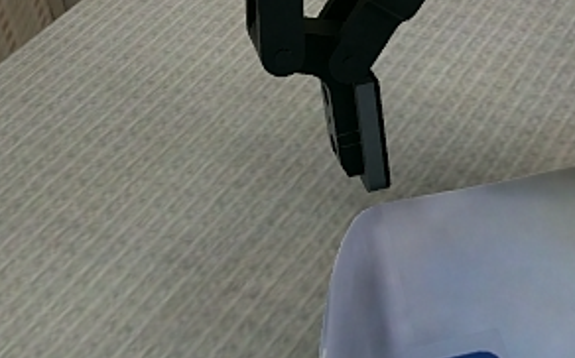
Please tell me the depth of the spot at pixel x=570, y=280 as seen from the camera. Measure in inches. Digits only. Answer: 9.5
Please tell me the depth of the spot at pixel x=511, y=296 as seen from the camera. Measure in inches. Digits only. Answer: 9.6
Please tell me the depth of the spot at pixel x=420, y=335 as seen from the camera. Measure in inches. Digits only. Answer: 9.5
